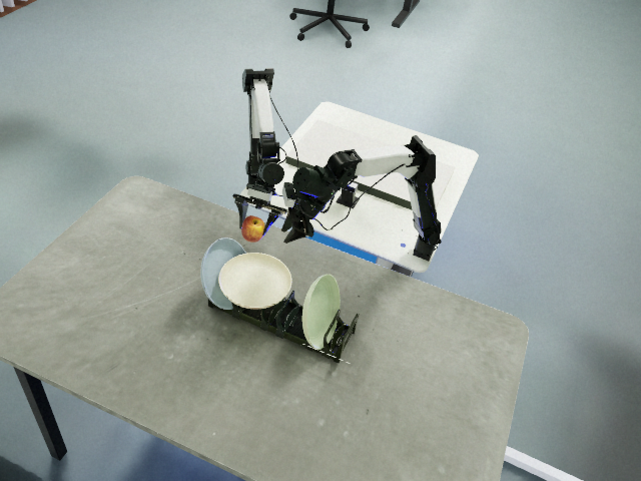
From this vantage point, how far off is point (61, 184)?

Roughly 3.04 m

From the camera's point of view, is the cream plate at (266, 280) or point (264, 454) farther away?

The cream plate at (266, 280)

nearer the camera? point (34, 461) or point (98, 380)

Point (98, 380)

what depth is point (128, 261) at

Roughly 1.72 m

Find the depth of point (242, 318).

Roughly 1.61 m

